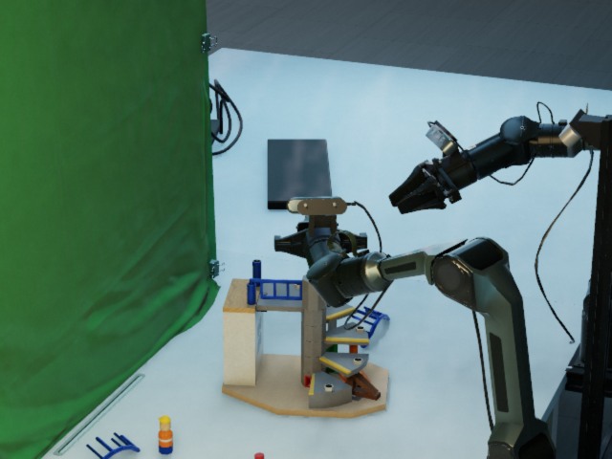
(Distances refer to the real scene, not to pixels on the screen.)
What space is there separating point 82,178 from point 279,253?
0.774 metres

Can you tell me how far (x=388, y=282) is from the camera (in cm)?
243.6

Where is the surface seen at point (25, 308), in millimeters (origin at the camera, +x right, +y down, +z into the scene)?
(-425, 120, 2567)

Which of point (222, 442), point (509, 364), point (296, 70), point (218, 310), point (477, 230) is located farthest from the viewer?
point (296, 70)

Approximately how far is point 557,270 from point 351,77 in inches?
53.79

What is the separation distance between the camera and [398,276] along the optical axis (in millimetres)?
2401

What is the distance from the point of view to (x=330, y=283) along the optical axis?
247.5cm

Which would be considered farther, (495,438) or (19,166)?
(19,166)

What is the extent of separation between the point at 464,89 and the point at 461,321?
57.73 inches

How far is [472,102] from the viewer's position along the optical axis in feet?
14.242

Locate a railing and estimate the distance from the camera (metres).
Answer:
(128, 443), 2.649 metres

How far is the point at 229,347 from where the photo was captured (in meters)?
2.797

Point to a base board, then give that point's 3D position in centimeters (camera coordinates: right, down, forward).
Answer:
[271, 386], at (-5.8, 26.1, 281.6)

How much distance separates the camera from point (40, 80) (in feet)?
8.261

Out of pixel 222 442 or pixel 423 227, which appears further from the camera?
pixel 423 227

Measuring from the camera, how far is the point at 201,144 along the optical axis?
3.112m

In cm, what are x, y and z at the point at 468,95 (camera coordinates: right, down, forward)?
(42.1, -34.9, 440.3)

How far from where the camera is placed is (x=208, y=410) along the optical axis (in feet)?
9.063

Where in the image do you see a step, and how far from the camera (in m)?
(333, 389), 2.746 m

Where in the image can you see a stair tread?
(351, 363)

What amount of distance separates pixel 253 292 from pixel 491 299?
0.585 m
